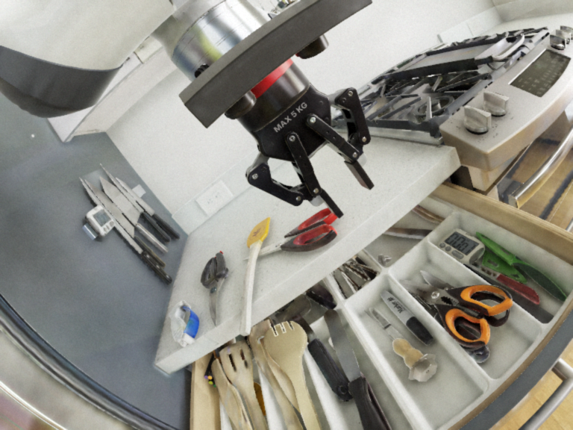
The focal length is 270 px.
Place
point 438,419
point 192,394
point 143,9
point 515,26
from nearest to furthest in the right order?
1. point 143,9
2. point 438,419
3. point 192,394
4. point 515,26

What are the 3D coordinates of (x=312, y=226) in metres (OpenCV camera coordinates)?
(0.045, 0.019, 0.448)

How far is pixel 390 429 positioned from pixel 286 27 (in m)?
0.421

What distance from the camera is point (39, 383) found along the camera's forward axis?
194 mm

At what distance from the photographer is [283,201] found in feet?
2.185

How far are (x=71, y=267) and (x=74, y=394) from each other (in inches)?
9.03

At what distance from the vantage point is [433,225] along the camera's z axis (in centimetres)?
50.4

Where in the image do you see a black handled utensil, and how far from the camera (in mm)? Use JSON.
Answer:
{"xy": [336, 331], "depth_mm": 403}

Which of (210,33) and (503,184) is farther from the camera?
(503,184)

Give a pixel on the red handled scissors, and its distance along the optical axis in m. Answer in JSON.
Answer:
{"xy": [297, 241], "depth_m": 0.441}

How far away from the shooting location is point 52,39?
0.250ft

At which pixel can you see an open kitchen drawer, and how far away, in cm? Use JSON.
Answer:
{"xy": [558, 340], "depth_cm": 13.2}

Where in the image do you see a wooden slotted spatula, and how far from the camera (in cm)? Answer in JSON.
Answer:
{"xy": [238, 375], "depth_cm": 42.3}

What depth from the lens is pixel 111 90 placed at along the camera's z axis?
519 mm

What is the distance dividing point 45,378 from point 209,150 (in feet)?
2.793

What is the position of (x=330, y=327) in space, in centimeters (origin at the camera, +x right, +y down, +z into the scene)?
(7.4, 18.8, 41.6)

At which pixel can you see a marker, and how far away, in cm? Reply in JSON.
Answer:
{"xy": [404, 318], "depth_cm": 37.0}

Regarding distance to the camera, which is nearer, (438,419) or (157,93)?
(438,419)

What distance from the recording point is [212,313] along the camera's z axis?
42.8cm

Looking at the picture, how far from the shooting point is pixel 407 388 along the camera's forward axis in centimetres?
28.9

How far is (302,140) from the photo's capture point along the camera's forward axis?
241mm

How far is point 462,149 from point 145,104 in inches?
37.85
